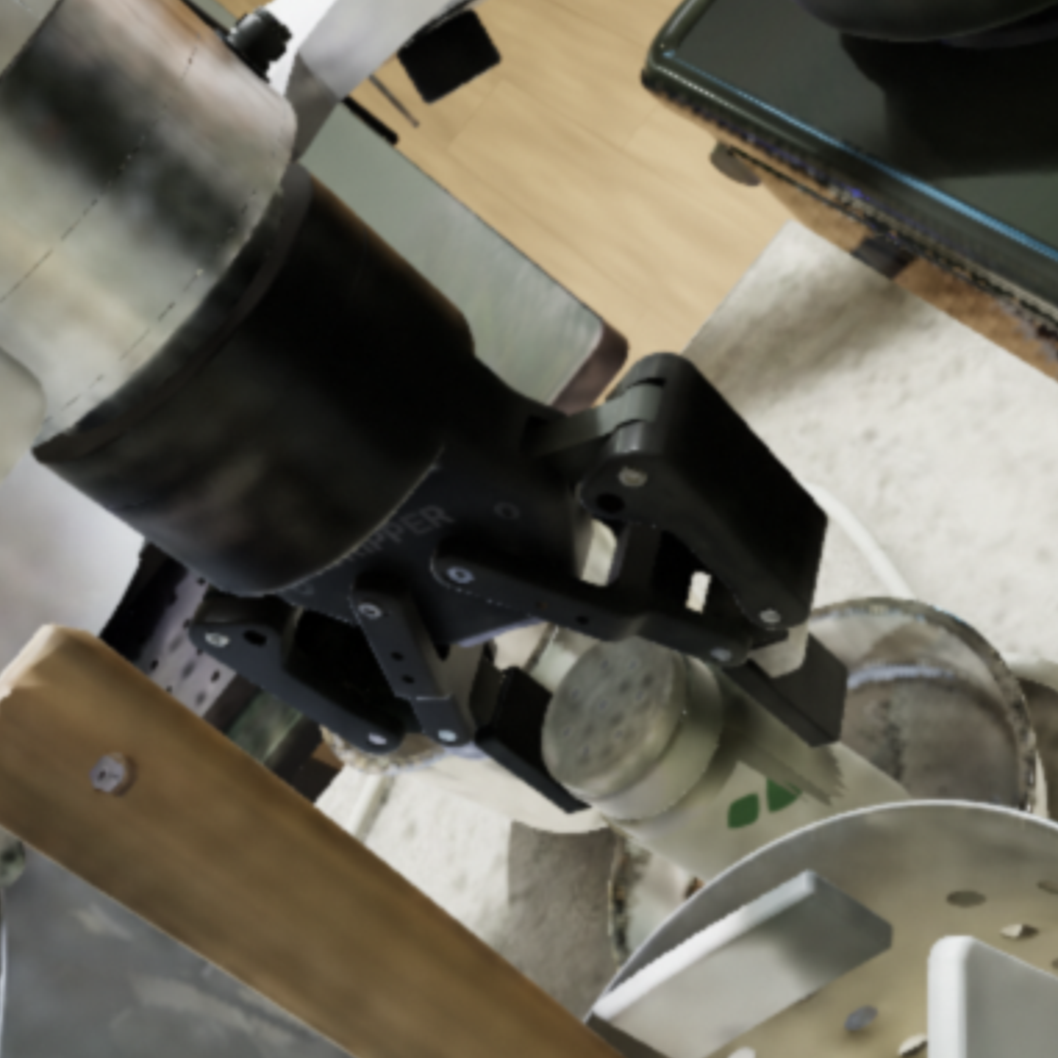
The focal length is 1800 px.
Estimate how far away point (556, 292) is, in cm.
81.7
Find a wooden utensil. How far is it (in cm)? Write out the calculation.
Location: (442, 1003)
Edges: (300, 1019), (407, 879)
Span in the image = √((407 − 300)² + (1019 − 879)²) = 176 px
Actual span ≈ 2.2 cm
Depth = focal length × actual span ÷ span in the image = 1800 × 2.2 ÷ 176 = 22.5 cm
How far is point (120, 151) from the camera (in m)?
0.29
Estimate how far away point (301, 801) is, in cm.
23.1
